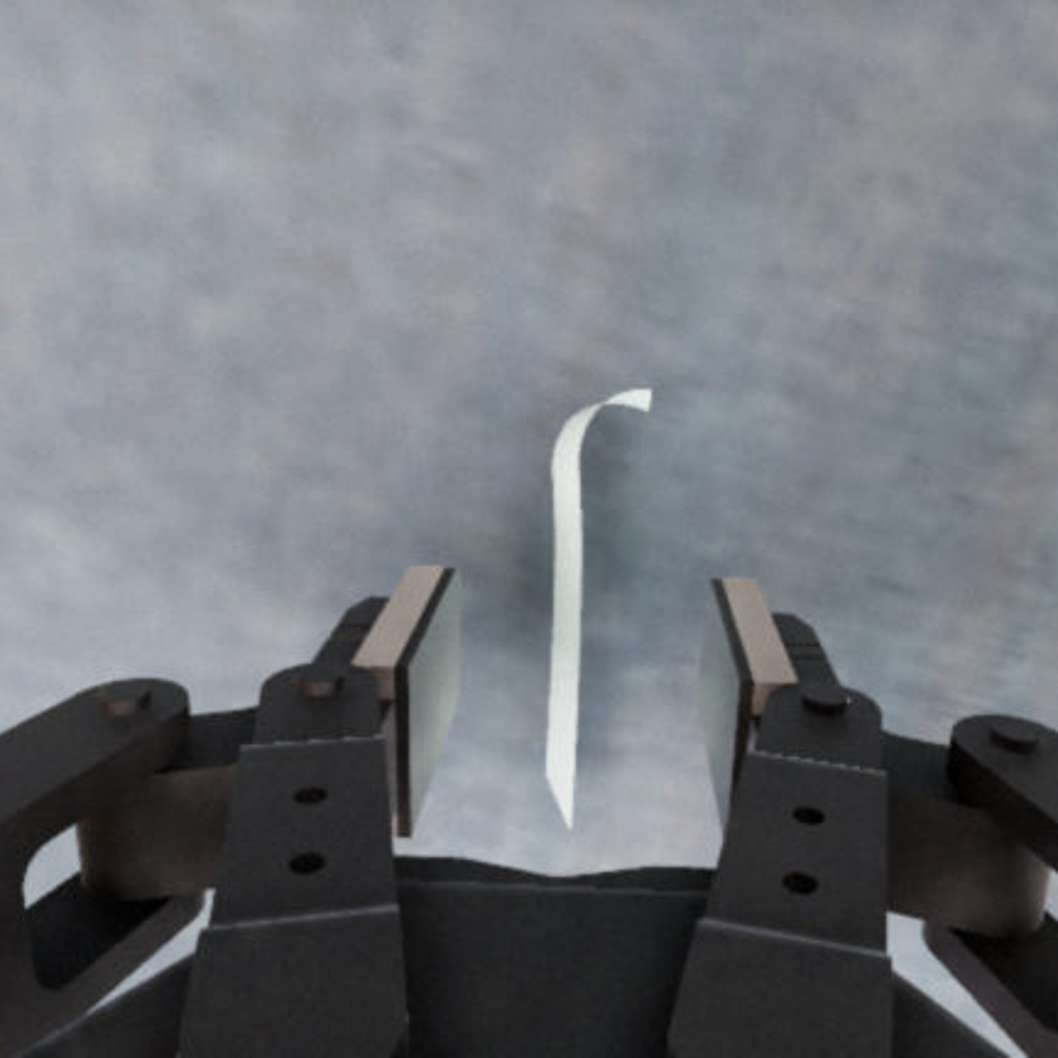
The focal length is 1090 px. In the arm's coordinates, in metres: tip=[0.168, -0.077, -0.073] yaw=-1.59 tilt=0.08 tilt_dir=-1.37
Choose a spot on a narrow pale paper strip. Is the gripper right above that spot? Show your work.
Narrow pale paper strip: at (562, 633)
Where the gripper would land: (576, 624)
Error right in the image ~ -0.002 m
Error up in the image ~ -0.005 m
Image right, in the arm's axes = (cos(yaw), sin(yaw)) = (cos(-1.59), sin(-1.59)) = (-0.019, -1.000)
Image up, in the arm's axes = (-sin(yaw), cos(yaw)) = (1.000, -0.019)
Move = error right * image right + error up * image up = -0.002 * (-0.019, -1.000) + (-0.005) * (1.000, -0.019) = (-0.005, 0.002) m
Goal = tip + move = (0.168, -0.077) + (-0.005, 0.002) = (0.163, -0.075) m
Distance to move = sqrt((-0.005)**2 + 0.002**2) = 0.005 m
Lined up (within 0.02 m)? 0.005 < 0.02, so yes
